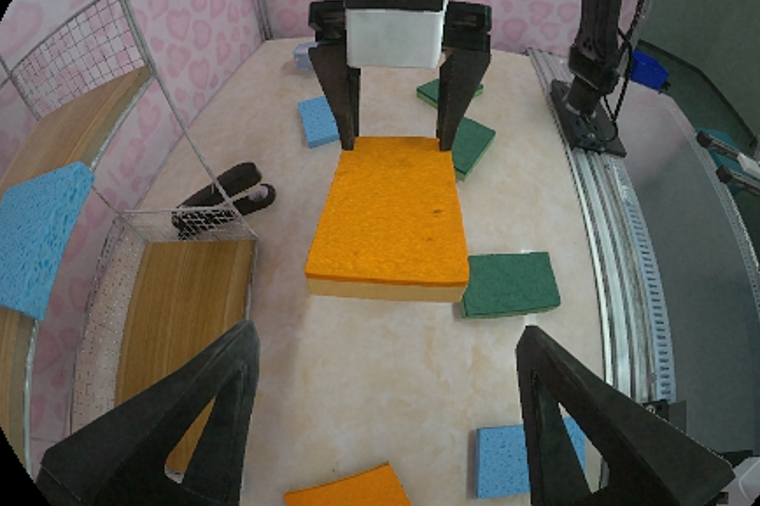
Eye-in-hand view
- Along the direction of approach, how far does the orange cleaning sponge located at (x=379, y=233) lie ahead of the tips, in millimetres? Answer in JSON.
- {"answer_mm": 52}
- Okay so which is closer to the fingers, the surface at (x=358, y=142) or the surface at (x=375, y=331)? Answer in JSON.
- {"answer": "surface at (x=358, y=142)"}
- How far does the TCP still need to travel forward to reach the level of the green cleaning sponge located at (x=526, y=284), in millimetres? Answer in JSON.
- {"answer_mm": 178}
